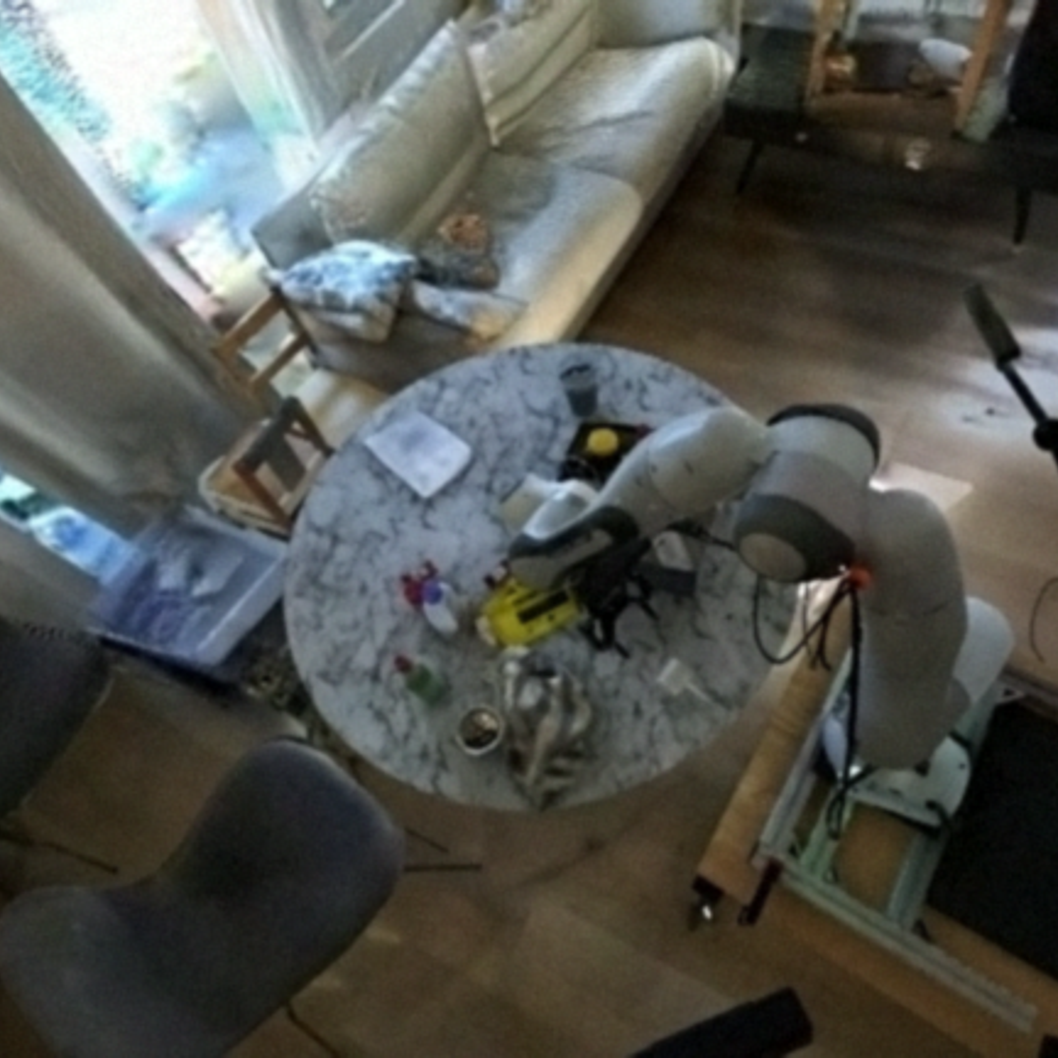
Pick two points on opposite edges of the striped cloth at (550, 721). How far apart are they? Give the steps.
Real span ~ 14.5 cm
Edges: (507, 735), (589, 709)
Apparent span = sqrt((589 - 507)**2 + (735 - 709)**2) = 86 px
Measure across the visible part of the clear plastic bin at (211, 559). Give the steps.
Real span ~ 52.0 cm
Edges: (110, 562), (264, 613)
Apparent span = sqrt((264 - 110)**2 + (613 - 562)**2) = 162 px
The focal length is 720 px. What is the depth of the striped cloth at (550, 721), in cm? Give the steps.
Distance = focal length * real span / apparent span = 720 * 14.5 / 86 = 121.4 cm
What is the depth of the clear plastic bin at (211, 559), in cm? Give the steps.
Distance = focal length * real span / apparent span = 720 * 52.0 / 162 = 231.1 cm
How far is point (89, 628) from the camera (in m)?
2.171
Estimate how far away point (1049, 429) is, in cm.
115.9
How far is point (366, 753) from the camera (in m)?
1.278
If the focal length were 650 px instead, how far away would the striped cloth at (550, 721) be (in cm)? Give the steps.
Distance = focal length * real span / apparent span = 650 * 14.5 / 86 = 109.6 cm
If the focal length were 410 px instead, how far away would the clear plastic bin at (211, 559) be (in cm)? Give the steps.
Distance = focal length * real span / apparent span = 410 * 52.0 / 162 = 131.6 cm
